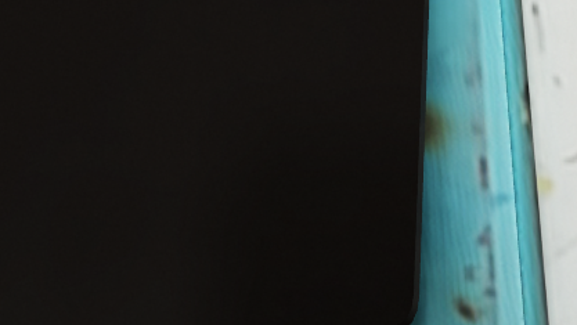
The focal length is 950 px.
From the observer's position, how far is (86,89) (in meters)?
0.148

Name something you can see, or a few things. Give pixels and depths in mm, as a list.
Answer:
- black phone [258, 140]: 148 mm

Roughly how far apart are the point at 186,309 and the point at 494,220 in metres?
0.054

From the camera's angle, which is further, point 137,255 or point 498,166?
point 498,166

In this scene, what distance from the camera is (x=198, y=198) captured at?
0.144m

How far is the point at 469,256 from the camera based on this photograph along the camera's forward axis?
0.511ft

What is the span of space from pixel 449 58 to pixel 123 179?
0.203 feet

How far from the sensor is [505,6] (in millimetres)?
171

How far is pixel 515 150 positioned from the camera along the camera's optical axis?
0.530ft

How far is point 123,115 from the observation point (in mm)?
147

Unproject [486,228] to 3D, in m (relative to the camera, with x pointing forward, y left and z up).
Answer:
(0.158, -0.032, -0.011)

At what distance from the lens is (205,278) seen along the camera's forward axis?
14.0 cm

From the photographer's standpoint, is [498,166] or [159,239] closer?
[159,239]

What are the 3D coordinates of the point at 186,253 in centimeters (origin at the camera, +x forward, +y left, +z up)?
(14.1, 1.5, -1.4)

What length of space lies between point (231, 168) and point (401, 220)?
2.7 cm

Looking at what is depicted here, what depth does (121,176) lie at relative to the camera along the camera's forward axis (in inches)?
5.67

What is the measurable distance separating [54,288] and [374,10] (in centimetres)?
6.8
